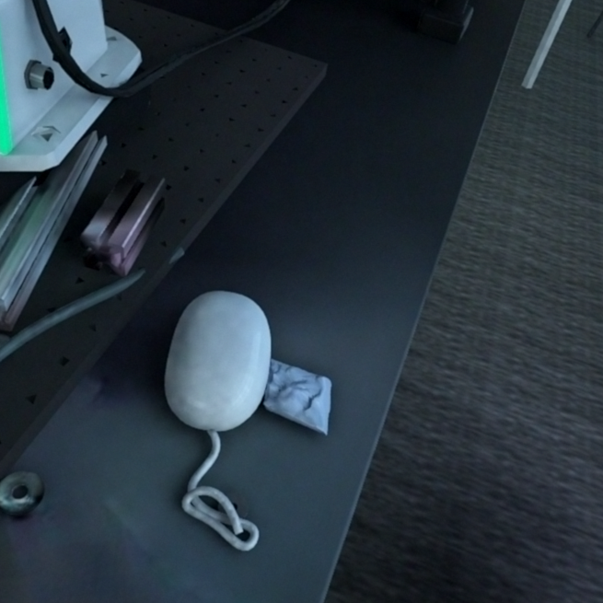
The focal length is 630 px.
Operator: How much farther from the camera is the point at [213, 50] than the small marbled packet at [301, 392] in mm? Leave out the unit.
Robot: 236
Operator: The washer at [2, 489] is less than 600mm from camera, true? True or false?
Robot: True.
Operator: What's the length of the vector from the point at [228, 323] to the point at [213, 50] in mm? Leave out the unit.
Robot: 340
